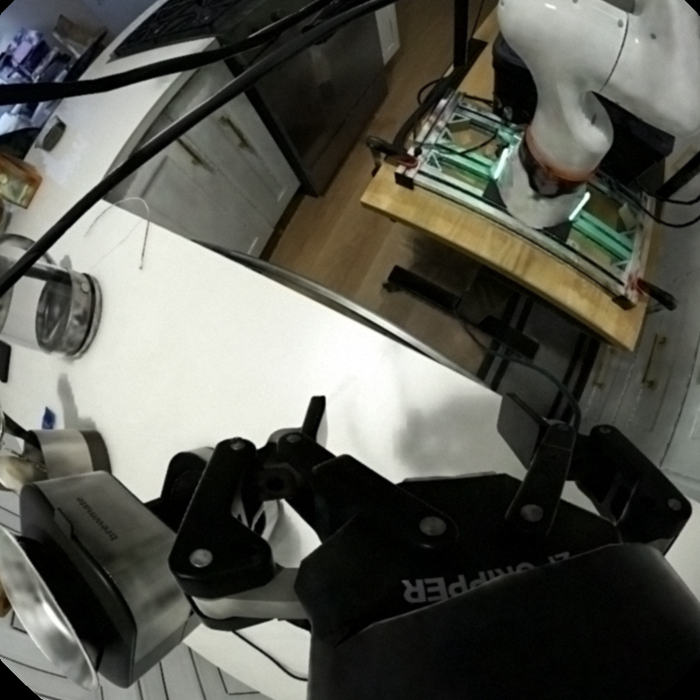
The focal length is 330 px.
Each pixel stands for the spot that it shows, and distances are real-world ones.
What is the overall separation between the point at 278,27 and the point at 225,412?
38.7 centimetres

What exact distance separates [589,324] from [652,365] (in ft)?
1.37

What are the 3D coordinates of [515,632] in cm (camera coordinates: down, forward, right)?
(3.2, 2.3, 1.8)

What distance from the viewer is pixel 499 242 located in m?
0.52

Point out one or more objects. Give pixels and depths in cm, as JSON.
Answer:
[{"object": "teal cable", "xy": [547, 373], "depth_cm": 45.2}, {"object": "cabinet door", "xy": [234, 151], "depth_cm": 85.2}]

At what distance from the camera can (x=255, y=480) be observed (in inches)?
3.90

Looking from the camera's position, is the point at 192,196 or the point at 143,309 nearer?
the point at 143,309

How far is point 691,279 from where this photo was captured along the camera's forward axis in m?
0.52

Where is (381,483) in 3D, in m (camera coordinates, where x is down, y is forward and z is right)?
(0.033, 0.077, 0.008)

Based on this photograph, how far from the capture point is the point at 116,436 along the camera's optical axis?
0.42m

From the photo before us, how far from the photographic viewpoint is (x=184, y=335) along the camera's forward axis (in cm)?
40.6

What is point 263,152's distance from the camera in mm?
967

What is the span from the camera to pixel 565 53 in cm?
16.6

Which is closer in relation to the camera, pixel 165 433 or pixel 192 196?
pixel 165 433

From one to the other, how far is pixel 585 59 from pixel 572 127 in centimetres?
10.0

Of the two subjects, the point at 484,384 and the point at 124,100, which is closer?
the point at 484,384

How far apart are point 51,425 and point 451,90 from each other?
1.08m

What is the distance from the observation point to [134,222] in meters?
0.46
